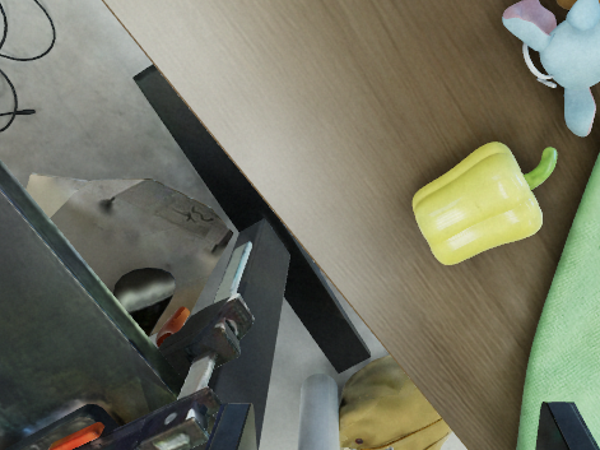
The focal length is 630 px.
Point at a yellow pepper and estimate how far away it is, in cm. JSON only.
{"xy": [491, 195], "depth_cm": 28.9}
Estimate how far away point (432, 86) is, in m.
0.311
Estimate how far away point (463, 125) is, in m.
0.319
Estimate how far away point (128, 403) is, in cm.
37.1
